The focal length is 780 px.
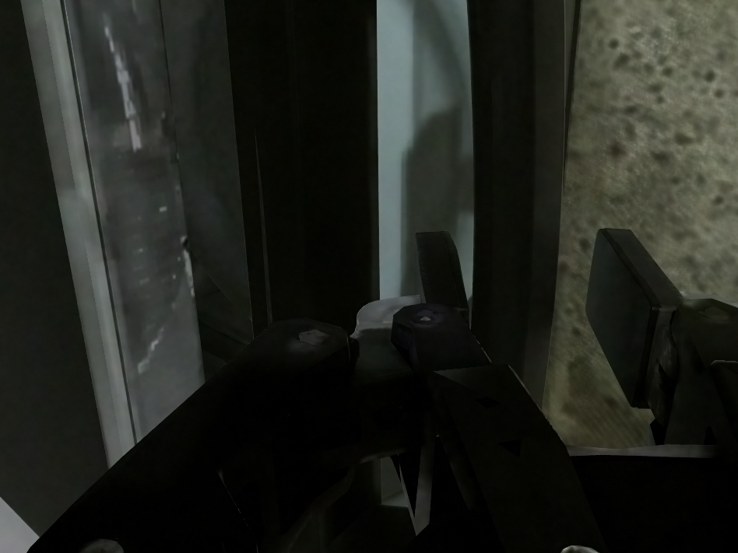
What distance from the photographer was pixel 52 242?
0.207 m

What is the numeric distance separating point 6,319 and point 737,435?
0.227m

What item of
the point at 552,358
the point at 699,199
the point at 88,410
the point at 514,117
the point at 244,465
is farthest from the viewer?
the point at 552,358

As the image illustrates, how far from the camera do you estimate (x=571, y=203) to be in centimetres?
34.2

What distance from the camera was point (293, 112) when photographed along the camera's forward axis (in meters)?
0.143

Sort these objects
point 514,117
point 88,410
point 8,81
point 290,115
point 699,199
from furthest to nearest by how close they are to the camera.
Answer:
1. point 699,199
2. point 88,410
3. point 8,81
4. point 290,115
5. point 514,117

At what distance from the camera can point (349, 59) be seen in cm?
15.1

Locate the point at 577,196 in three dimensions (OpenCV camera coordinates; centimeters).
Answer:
(9.0, -3.5, 33.8)

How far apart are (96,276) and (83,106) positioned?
0.143 feet

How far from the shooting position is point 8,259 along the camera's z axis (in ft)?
0.766

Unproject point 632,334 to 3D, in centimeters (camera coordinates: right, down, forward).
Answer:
(4.8, 1.1, 14.1)

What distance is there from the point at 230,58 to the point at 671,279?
0.770 feet

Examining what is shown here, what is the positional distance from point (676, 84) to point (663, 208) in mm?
49

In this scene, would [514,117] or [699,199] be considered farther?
[699,199]

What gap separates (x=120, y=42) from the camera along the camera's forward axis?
0.186 m

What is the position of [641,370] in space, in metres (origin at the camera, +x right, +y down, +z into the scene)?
(0.048, 0.017, 0.136)

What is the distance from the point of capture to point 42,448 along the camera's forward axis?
268mm

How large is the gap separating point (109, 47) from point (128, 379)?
89 mm

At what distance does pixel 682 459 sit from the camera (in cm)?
9.5

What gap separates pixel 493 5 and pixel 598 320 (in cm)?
7.3

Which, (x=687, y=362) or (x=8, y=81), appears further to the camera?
(x=8, y=81)

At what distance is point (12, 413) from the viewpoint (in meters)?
0.279

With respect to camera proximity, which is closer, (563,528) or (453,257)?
(563,528)
